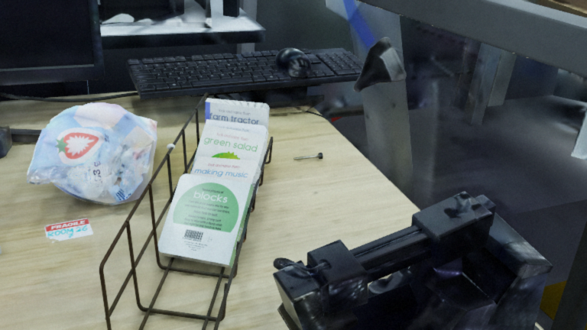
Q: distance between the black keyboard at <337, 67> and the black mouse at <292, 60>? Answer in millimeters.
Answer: It comes to 107mm.
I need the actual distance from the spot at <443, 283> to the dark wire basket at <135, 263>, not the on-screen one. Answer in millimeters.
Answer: About 300mm, straight-line.
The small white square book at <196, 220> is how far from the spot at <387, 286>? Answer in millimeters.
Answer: It's about 229mm.
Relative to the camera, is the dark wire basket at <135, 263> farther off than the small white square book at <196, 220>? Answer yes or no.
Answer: no
